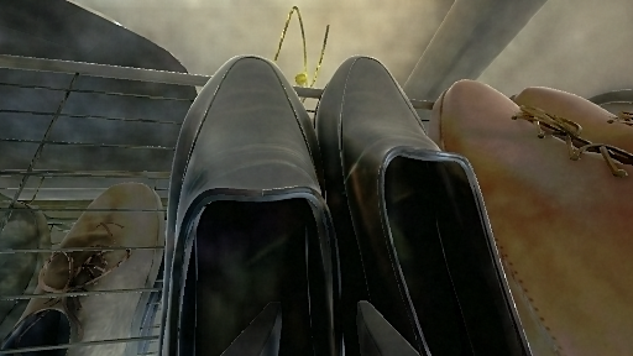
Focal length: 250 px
distance from camera to the surface at 106,71?
23.3 cm
does the camera sit more than 50 cm from the shoe rack at 97,69
True or false?
False
distance from camera to the surface at 31,250?
16.1 cm
For the surface at 488,341 and the surface at 594,287, which is farther from the camera?
The surface at 594,287
Estimate how far from the lens the surface at 220,150 is.
13.1 cm
Which is the more faraway one, the surface at 266,11 or the surface at 414,57?
The surface at 414,57
